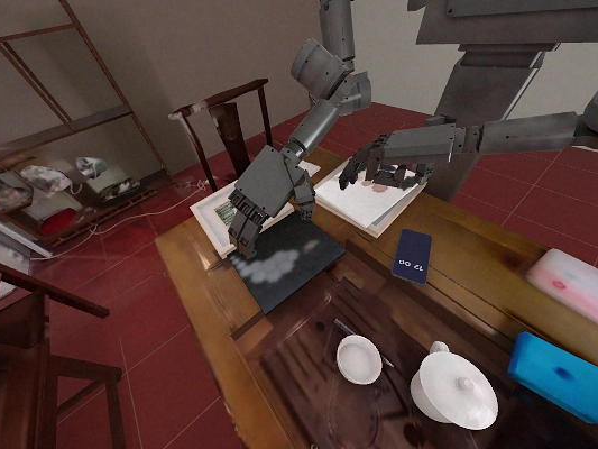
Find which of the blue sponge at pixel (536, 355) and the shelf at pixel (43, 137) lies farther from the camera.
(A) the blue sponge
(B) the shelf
B
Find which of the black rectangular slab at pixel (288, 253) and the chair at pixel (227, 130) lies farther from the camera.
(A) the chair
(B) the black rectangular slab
A
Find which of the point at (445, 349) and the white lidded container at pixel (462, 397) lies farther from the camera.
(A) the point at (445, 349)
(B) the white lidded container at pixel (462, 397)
A
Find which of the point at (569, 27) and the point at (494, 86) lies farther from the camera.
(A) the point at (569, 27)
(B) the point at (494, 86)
B
